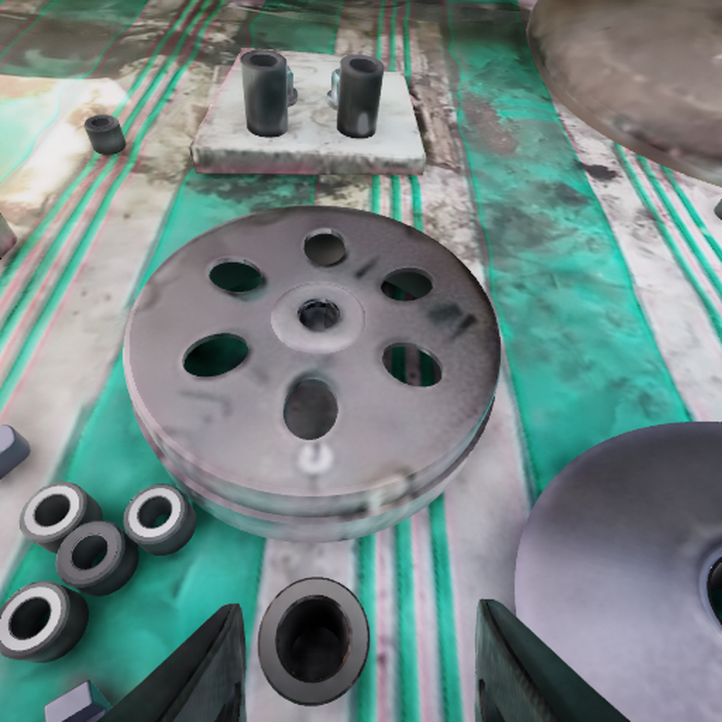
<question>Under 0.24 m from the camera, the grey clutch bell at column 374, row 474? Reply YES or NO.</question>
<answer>YES</answer>
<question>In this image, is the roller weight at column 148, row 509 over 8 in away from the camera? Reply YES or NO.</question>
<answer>NO</answer>
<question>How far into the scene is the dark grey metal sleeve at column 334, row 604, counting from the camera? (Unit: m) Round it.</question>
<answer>~0.11 m</answer>
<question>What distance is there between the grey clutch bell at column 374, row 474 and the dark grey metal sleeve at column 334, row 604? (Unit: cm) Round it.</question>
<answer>~4 cm</answer>
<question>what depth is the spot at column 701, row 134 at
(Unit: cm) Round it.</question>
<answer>~30 cm</answer>
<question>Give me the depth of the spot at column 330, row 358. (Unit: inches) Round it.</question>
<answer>~6 in</answer>
